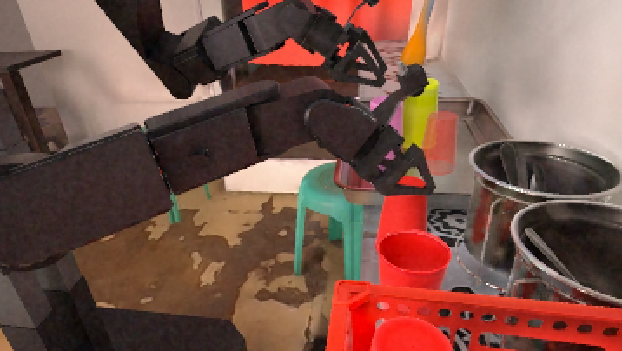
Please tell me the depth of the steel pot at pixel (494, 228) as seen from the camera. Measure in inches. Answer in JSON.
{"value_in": 20.0}
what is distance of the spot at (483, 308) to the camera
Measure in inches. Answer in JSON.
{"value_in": 12.3}
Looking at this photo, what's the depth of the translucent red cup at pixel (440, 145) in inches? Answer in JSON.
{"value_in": 30.6}
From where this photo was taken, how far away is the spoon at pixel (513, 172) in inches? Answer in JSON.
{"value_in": 22.4}
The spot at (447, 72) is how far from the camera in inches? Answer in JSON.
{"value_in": 58.0}
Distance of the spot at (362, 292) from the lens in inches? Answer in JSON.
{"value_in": 12.9}
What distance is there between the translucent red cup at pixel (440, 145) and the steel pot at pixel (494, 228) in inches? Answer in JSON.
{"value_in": 11.6}
